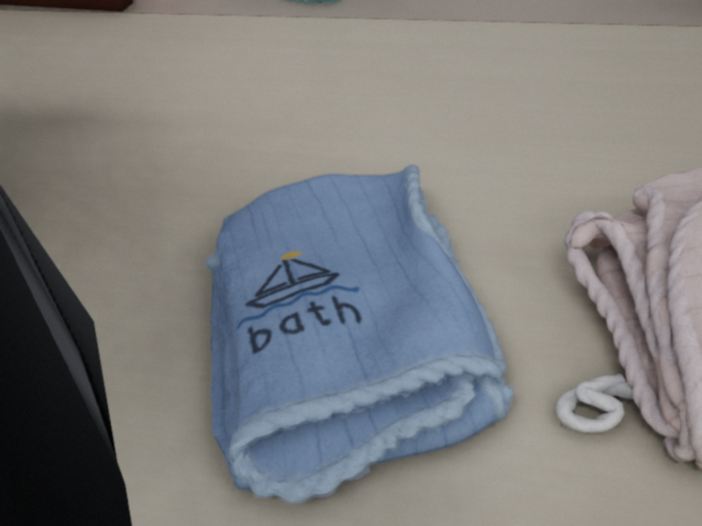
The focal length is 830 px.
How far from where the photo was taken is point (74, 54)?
26.08 inches

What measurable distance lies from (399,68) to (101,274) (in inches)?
10.76

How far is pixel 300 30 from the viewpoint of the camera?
66.4cm

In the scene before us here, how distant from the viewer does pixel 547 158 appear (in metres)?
0.496

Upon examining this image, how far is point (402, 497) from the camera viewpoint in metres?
0.322

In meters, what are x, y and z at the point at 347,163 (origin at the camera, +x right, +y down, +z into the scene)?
(-0.002, -0.060, 0.508)

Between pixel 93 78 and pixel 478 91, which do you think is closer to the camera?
pixel 478 91

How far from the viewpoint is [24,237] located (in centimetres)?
11.5

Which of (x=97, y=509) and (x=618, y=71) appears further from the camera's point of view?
(x=618, y=71)

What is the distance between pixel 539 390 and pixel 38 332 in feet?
0.913

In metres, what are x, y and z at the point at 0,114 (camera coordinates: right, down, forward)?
(-0.249, -0.106, 0.593)

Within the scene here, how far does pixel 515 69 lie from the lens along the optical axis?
1.919 ft

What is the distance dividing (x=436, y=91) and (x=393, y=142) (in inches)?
2.77

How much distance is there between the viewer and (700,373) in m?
0.304

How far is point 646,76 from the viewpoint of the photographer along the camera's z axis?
56.3 cm

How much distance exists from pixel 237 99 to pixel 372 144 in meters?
0.117

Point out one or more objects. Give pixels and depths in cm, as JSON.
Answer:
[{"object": "blue towel", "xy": [318, 320], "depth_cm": 35.2}]

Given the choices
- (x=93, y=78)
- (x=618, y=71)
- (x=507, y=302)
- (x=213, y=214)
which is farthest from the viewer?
(x=93, y=78)
